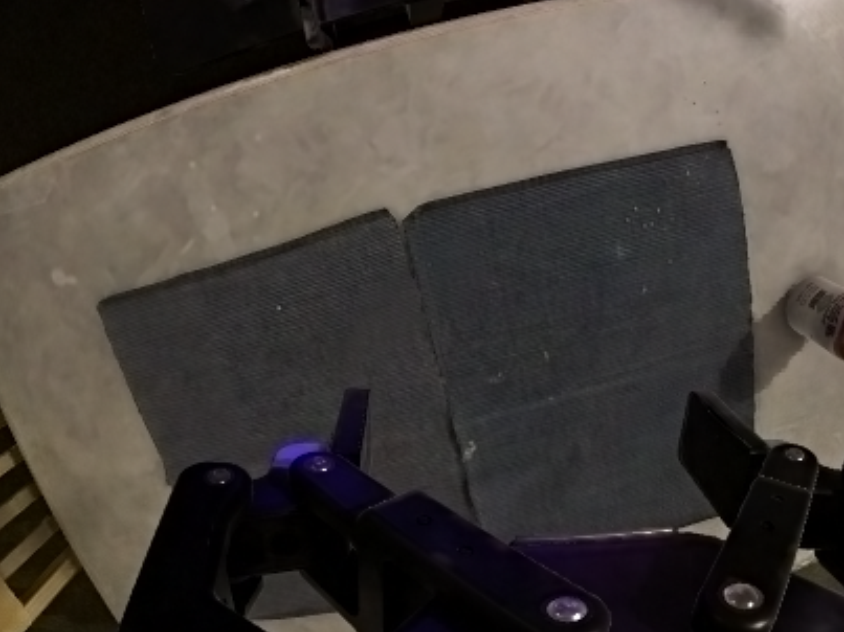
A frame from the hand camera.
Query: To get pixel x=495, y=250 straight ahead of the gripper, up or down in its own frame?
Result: down
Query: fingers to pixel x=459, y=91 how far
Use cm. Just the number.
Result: 42
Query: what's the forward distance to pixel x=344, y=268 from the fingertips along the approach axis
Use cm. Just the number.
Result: 40
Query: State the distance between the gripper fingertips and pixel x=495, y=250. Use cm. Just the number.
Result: 40
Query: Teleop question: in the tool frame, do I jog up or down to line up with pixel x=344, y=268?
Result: down
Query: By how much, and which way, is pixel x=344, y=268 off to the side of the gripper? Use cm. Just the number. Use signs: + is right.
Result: -10
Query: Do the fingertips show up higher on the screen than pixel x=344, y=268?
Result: no
